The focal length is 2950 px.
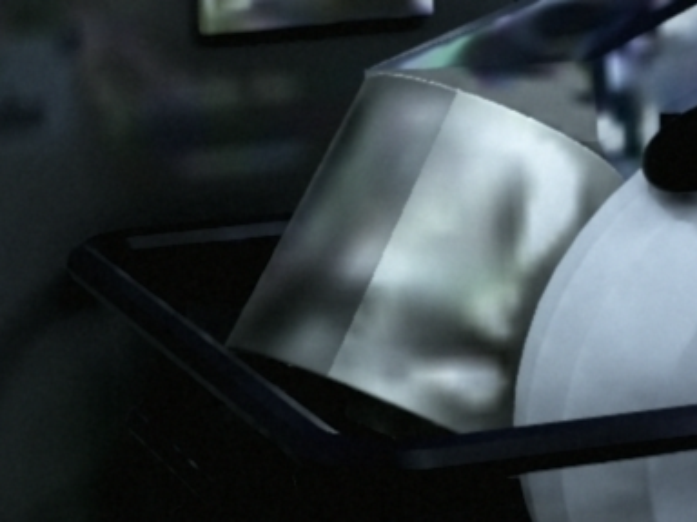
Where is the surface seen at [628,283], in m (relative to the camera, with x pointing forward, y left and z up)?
(0.637, -0.061, -0.005)

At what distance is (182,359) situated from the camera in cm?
70.5

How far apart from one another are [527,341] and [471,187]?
0.043 m

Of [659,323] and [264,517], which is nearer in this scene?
[659,323]

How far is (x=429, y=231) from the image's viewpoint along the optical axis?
2.215ft

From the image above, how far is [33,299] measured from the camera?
2.792 ft

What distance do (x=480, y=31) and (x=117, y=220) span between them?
0.474 feet

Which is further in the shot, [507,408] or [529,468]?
[507,408]

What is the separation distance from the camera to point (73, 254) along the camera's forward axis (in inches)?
32.34

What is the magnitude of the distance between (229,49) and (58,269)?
0.081 metres

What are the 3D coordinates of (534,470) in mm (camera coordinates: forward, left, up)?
(609, -38, -43)

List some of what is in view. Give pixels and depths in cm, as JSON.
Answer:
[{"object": "black wire basket", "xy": [672, 435], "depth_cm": 61.6}]

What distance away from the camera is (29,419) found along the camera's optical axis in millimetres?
856

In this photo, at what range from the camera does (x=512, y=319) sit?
2.223 feet

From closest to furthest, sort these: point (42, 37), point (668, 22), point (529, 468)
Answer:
point (529, 468)
point (668, 22)
point (42, 37)

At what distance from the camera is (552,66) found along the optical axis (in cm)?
72.7

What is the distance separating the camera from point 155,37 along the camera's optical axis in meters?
0.853

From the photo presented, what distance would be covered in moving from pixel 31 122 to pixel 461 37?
142mm
